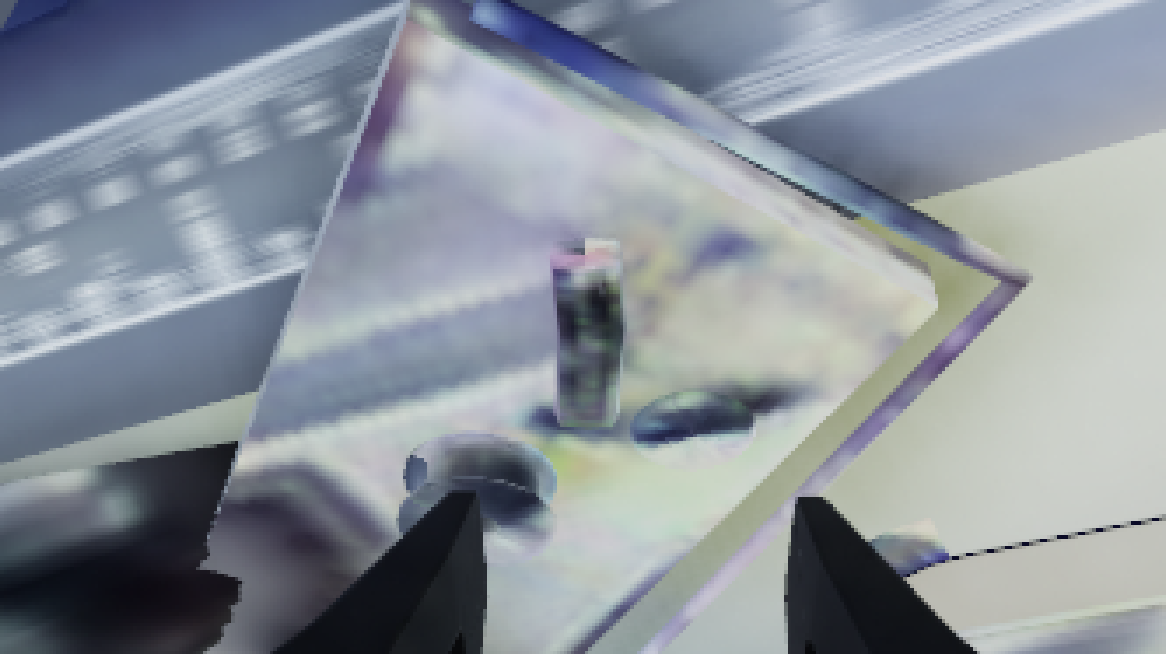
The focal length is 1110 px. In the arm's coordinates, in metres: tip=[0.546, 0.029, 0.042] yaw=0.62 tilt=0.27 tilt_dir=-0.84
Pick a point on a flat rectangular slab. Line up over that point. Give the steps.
Flat rectangular slab: pixel (463, 260)
Spot straight below the gripper: (632, 374)
Gap right in the image ≈ -0.018 m
Gap up in the image ≈ 0.019 m
Image right, in the arm's axes = (cos(yaw), sin(yaw)) = (cos(0.62), sin(0.62)) = (0.814, 0.581)
Image up, in the arm's axes = (-sin(yaw), cos(yaw)) = (-0.581, 0.814)
Move = gap right * image right + gap up * image up = -0.018 * (0.814, 0.581) + 0.019 * (-0.581, 0.814) = (-0.026, 0.005) m
Goal = tip + move = (0.546, 0.029) + (-0.026, 0.005) = (0.520, 0.034) m
Distance to move = sqrt((-0.026)^2 + 0.005^2) = 0.026 m
Already lined up (within 0.02 m)? 0.026 >= 0.02, so no
